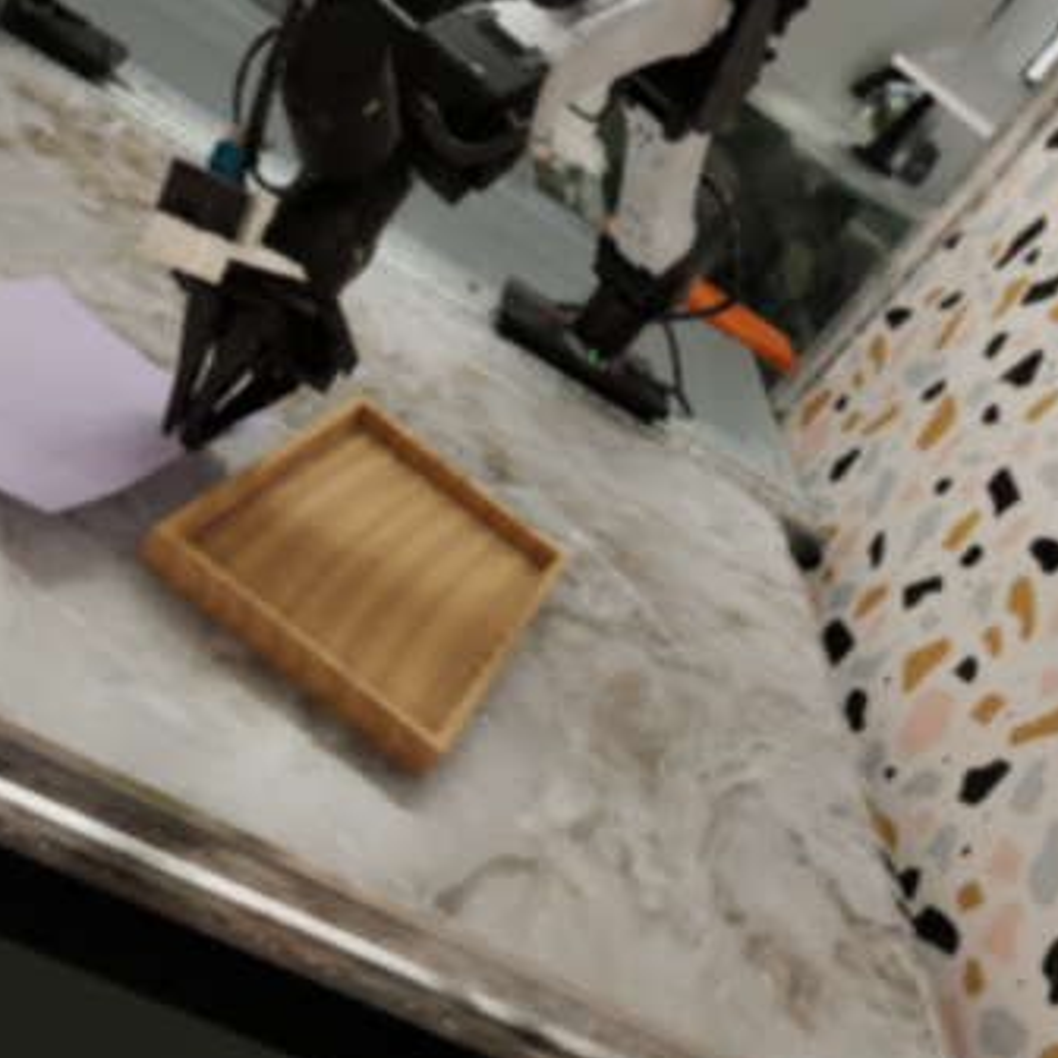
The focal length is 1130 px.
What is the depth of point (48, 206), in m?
0.806
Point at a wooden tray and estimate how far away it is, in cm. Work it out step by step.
Position in the image: (313, 669)
Opposite edges: (158, 548), (434, 764)
Span in the image = sqrt((434 - 158)^2 + (764 - 548)^2) = 350 px
Actual span ≈ 18.3 cm
Depth = focal length * actual span / span in the image = 1130 * 18.3 / 350 = 59.1 cm
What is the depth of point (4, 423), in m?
0.610
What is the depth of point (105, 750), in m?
0.503
